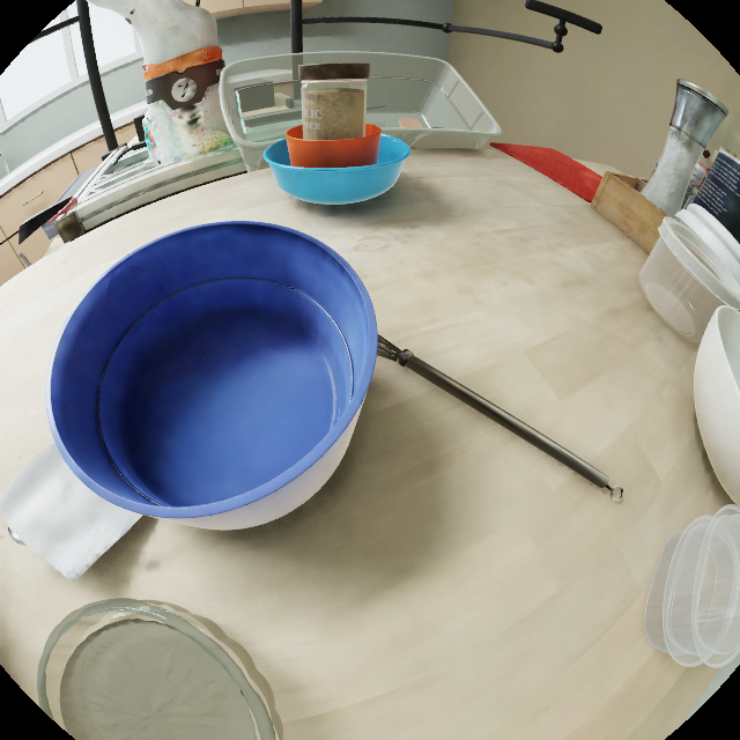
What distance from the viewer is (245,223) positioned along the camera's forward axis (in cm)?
11.0

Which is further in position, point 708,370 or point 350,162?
point 350,162

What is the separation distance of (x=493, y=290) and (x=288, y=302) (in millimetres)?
118

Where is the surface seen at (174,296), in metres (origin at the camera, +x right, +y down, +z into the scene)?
(-0.085, -0.032, 0.121)

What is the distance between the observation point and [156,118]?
0.285 m

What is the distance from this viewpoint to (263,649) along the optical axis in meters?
0.078

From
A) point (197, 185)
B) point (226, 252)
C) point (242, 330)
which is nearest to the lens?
point (226, 252)

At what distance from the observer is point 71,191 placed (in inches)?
14.83

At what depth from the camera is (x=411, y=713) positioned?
0.065 metres

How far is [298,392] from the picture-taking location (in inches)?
5.06

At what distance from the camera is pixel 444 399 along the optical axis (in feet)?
0.449

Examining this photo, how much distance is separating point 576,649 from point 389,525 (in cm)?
9.6

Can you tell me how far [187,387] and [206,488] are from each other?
4.4 cm

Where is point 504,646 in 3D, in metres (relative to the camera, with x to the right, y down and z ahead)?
(0.048, 0.098, 0.079)

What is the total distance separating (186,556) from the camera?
0.307ft

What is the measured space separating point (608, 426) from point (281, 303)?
0.553 feet
